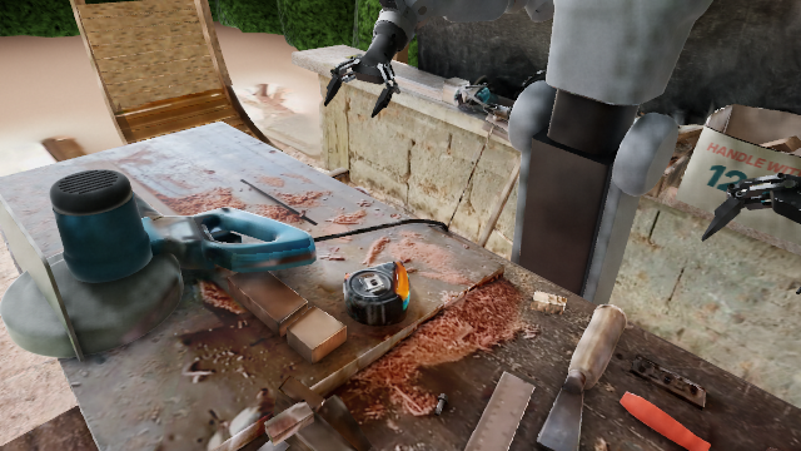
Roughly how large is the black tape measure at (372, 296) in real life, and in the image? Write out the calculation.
Real span ~ 8.4 cm
Edge pixels: (344, 302), (410, 289)
Span in the image = sqrt((410 - 344)**2 + (302 - 289)**2) = 67 px
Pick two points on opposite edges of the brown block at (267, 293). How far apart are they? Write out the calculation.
Real span ~ 5.3 cm
Edge pixels: (251, 312), (280, 280)
Span in the image = sqrt((280 - 251)**2 + (312 - 280)**2) = 43 px
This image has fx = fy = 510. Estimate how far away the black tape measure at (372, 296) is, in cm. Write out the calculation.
Distance from the camera = focal length * real span / span in the image = 510 * 8.4 / 67 = 63.9 cm
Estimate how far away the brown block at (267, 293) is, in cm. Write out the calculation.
Distance from the camera = focal length * real span / span in the image = 510 * 5.3 / 43 = 62.9 cm
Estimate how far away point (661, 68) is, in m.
0.81
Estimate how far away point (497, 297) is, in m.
0.70
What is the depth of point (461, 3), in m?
1.04
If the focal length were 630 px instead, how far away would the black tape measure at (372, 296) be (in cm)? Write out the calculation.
Distance from the camera = focal length * real span / span in the image = 630 * 8.4 / 67 = 79.0 cm
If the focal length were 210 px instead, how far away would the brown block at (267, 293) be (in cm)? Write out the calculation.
Distance from the camera = focal length * real span / span in the image = 210 * 5.3 / 43 = 25.9 cm
